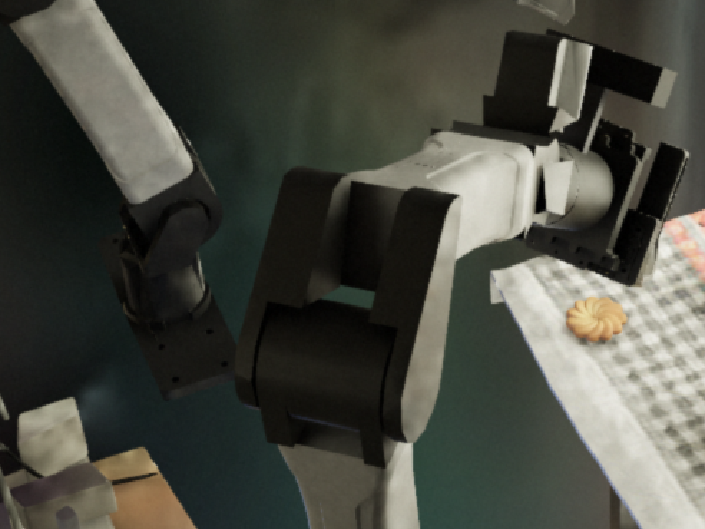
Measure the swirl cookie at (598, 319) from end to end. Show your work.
Actual size: about 4.7 cm
Endpoints: (566, 319), (625, 319)
Apparent size = 625 - 566 = 59 px
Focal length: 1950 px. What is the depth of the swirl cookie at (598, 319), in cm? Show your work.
Depth = focal length * actual size / apparent size = 1950 * 4.7 / 59 = 155.3 cm
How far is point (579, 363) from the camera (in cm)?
150.4
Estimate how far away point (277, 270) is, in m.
0.97
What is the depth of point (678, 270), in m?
1.58
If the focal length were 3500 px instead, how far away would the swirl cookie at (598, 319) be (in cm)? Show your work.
Depth = focal length * actual size / apparent size = 3500 * 4.7 / 59 = 278.8 cm
